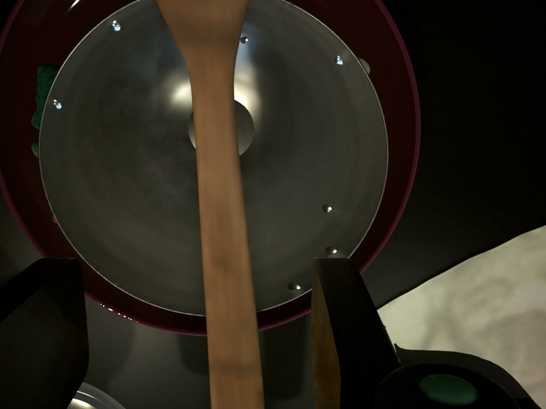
> Let me know the depth of the surface at (x=141, y=191).
[A] 0.23 m
[B] 0.45 m
A
> From this vantage point, how far off is the surface at (x=137, y=187)?
[A] 0.03 m
[B] 0.06 m
[C] 0.12 m
[D] 0.23 m
D
> How far away from the viewer does the wooden spoon located at (x=229, y=326) sit?
[A] 0.20 m
[B] 0.31 m
[C] 0.76 m
[D] 0.48 m
A
> What is the distance between the camera and the surface at (x=165, y=59)?
[A] 1.16 m
[B] 0.21 m
[C] 0.37 m
[D] 0.66 m
B
> The surface at (x=55, y=163) and the surface at (x=467, y=55): which one is nearer to the camera?
[A] the surface at (x=467, y=55)
[B] the surface at (x=55, y=163)
B
> What is the depth value of the surface at (x=112, y=122)?
[A] 0.04 m
[B] 0.12 m
[C] 0.07 m
[D] 0.21 m
D
> How far is the surface at (x=176, y=262) from me, looking through this camera?
[A] 0.22 m
[B] 0.42 m
[C] 0.80 m
[D] 0.12 m
A
